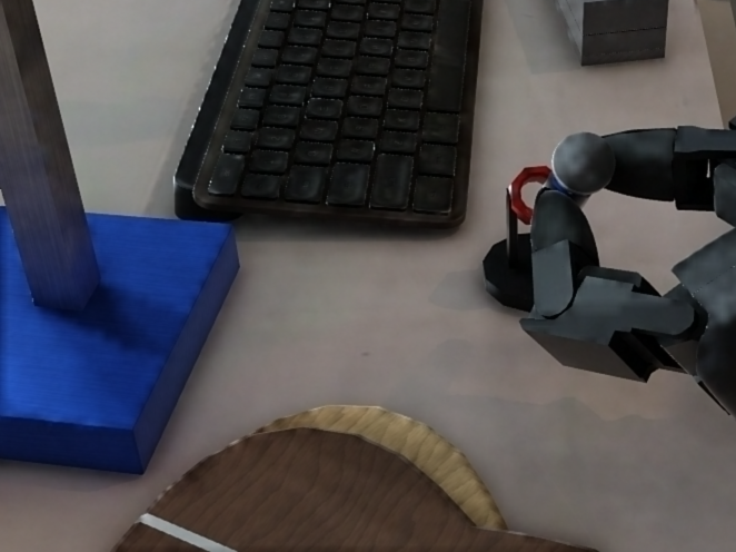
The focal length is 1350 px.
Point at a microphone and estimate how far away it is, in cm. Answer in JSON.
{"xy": [578, 164], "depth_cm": 43.6}
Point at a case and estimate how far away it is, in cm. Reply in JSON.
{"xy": [598, 19], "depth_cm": 68.0}
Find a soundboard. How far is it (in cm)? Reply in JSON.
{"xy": [479, 509], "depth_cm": 46.0}
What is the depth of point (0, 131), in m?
0.47
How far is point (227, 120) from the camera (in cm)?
63.6
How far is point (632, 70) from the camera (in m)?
0.69
